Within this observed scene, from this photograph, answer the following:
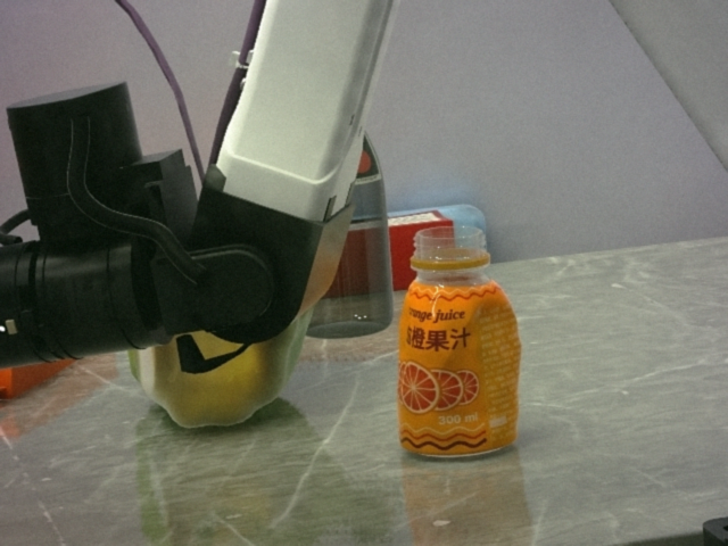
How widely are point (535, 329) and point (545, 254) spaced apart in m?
0.271

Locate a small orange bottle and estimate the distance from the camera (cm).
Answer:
(444, 410), 140.4 cm

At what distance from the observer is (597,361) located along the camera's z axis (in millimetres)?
1618

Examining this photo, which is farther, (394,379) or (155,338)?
(394,379)

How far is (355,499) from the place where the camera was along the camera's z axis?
1351 mm

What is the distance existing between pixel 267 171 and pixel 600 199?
2.681ft

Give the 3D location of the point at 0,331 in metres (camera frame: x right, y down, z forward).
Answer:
(-0.166, 0.027, 1.249)

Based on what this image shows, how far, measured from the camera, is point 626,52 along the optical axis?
197.9 centimetres

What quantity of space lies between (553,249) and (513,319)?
0.564 m

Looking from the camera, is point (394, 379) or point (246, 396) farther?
point (394, 379)

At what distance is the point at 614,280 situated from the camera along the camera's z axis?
73.24 inches

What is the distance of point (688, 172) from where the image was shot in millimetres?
2006

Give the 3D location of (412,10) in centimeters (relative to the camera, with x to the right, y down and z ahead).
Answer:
(3.4, -18.5, 193.3)

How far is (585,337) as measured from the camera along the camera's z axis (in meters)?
1.687

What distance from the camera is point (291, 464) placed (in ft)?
4.689

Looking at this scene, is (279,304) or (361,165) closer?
(279,304)

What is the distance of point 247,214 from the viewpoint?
47.49 inches

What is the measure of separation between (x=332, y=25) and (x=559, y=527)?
0.866 feet
